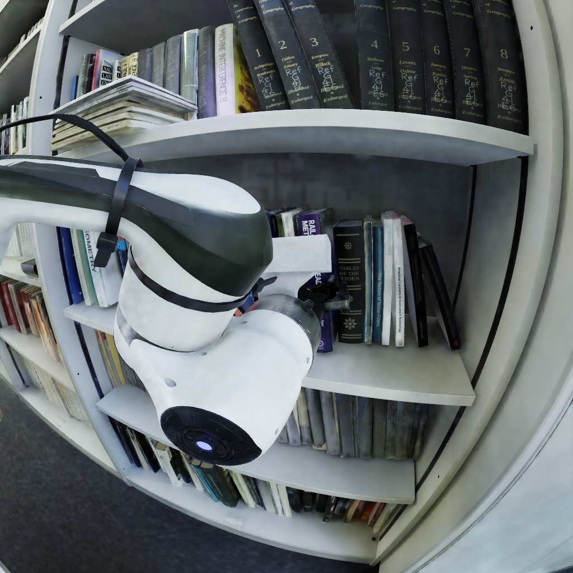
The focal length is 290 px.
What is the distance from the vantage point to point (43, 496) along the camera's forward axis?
26.48 inches

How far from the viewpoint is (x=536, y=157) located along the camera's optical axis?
0.247 meters

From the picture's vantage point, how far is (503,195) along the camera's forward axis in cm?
36.0

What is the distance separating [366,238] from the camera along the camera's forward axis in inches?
18.61

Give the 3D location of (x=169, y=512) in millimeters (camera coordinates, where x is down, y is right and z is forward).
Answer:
(859, -446, 798)

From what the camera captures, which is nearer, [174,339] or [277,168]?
[174,339]

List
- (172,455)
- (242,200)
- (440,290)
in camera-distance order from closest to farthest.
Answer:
(242,200) → (440,290) → (172,455)

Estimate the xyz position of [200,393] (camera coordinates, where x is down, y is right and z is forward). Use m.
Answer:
(0.065, -0.052, 0.161)

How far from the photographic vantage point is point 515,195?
318mm

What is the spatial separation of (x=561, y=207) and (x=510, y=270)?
0.126m

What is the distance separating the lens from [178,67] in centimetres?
45.6

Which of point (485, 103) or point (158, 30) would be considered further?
point (158, 30)

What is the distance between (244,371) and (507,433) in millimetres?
401

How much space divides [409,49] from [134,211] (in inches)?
17.13

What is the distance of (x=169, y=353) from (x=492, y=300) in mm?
468

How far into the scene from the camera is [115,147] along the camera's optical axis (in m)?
0.168

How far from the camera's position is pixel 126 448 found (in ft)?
2.729
